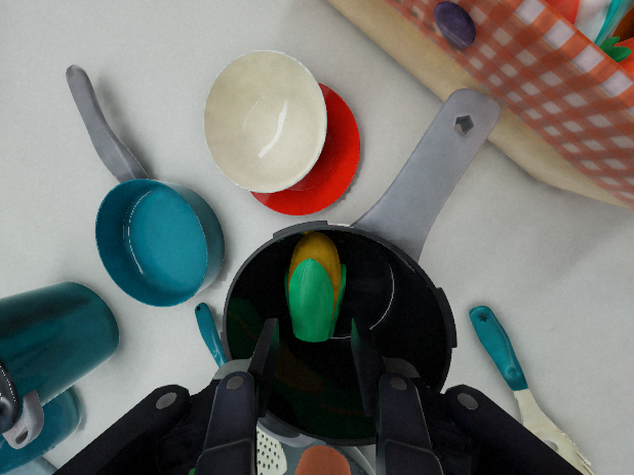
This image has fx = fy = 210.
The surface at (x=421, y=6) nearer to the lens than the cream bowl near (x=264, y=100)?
Yes.
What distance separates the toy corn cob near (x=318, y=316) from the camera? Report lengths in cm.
14.3 cm.
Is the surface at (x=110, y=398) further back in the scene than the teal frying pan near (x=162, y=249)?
Yes.
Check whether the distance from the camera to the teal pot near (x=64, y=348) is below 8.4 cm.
No.
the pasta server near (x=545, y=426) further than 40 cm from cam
No.
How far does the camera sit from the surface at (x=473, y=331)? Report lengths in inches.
7.0 in.
